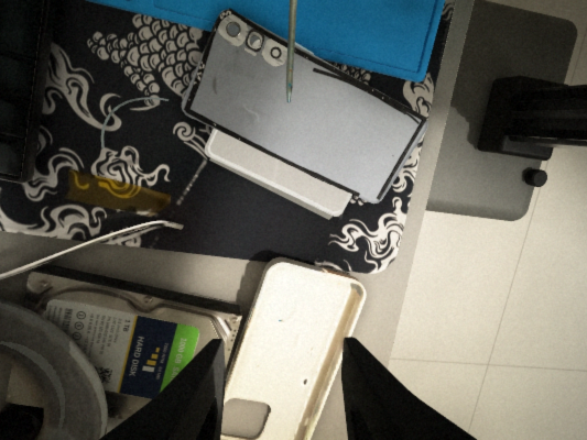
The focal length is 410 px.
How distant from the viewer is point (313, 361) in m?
0.336

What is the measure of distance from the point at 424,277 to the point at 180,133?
42.54 inches

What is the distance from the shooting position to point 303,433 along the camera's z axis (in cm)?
35.3

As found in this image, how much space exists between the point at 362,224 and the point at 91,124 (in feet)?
0.671

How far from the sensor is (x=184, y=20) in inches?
10.31

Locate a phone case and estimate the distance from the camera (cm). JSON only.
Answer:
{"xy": [278, 353], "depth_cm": 32.9}

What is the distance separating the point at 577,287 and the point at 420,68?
4.450ft

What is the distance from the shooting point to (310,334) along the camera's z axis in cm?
32.9

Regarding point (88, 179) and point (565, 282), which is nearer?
point (88, 179)

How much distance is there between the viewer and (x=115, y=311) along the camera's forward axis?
28.3cm

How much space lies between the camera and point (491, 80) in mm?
904

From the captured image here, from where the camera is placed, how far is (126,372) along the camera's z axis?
295mm

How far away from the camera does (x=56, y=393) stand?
11.29 inches

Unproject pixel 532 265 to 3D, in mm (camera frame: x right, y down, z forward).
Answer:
(740, 142, 1276)

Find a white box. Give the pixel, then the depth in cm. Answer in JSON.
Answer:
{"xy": [273, 172], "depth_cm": 28.9}

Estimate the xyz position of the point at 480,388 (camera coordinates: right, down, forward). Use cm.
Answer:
(61.8, 55.9, 135.9)

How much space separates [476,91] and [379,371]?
37.65 inches

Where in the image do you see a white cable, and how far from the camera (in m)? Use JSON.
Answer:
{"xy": [4, 275], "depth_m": 0.266}

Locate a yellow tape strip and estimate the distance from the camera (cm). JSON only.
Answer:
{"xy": [155, 201], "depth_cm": 29.0}

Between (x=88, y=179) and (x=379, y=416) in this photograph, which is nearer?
(x=379, y=416)

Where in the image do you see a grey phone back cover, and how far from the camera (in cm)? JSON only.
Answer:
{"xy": [357, 133], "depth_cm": 28.8}

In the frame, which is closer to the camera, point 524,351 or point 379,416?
point 379,416
